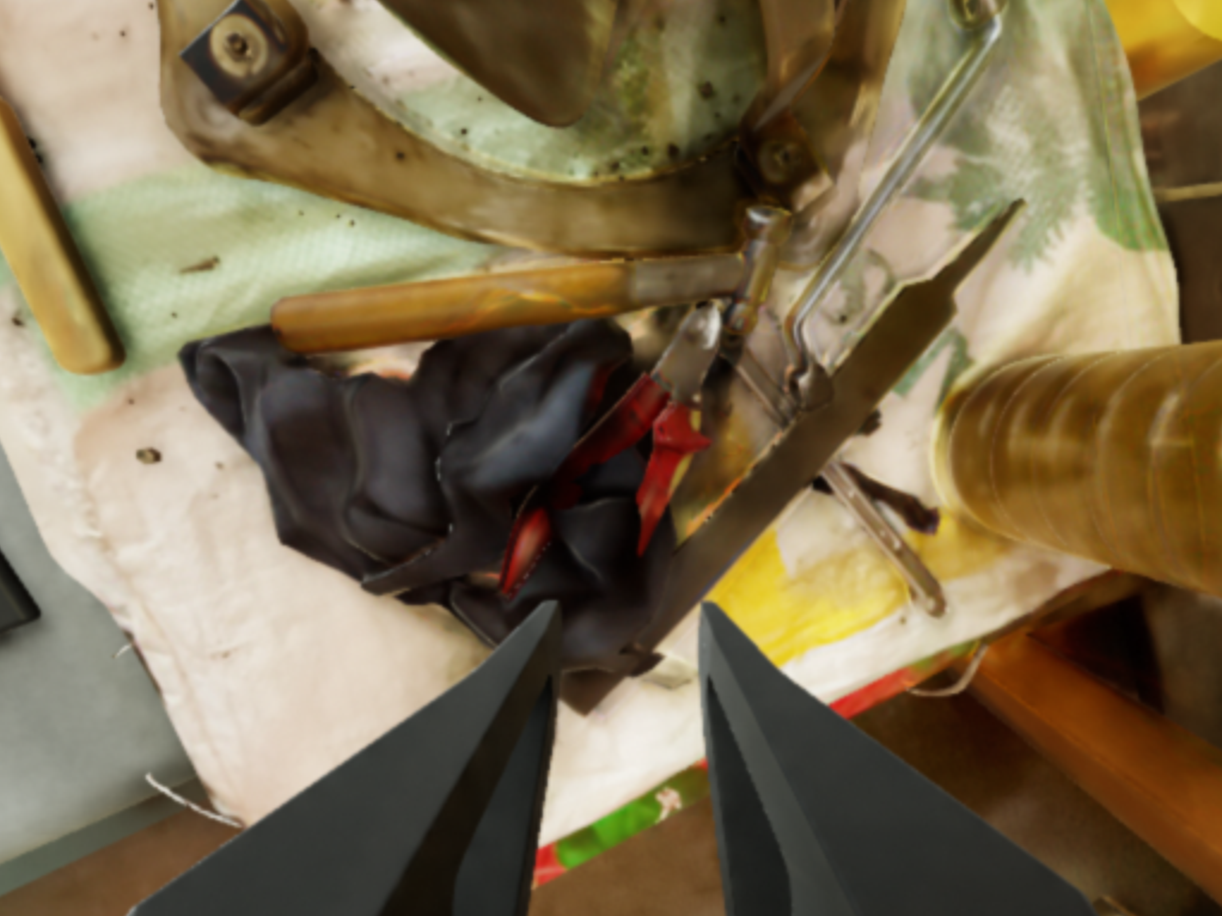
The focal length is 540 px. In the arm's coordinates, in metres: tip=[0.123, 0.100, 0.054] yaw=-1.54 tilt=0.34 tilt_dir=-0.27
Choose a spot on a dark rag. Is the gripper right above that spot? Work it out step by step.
Dark rag: pixel (350, 510)
Spot straight below the gripper: (606, 519)
Gap right in the picture ≈ -0.097 m
Gap up in the picture ≈ 0.004 m
Picture right, in the arm's axes = (cos(yaw), sin(yaw)) = (cos(-1.54), sin(-1.54)) = (0.031, -1.000)
Picture up, in the arm's axes = (-sin(yaw), cos(yaw)) = (1.000, 0.031)
Move = gap right × picture right + gap up × picture up = -0.097 × (0.031, -1.000) + 0.004 × (1.000, 0.031) = (0.001, 0.097) m
New position = tip + move = (0.123, 0.100) + (0.001, 0.097) = (0.124, 0.197) m
Length of the move = √(0.001² + 0.097²) = 0.097 m
Lined up (within 0.02 m)? 0.097 ≥ 0.02, so no
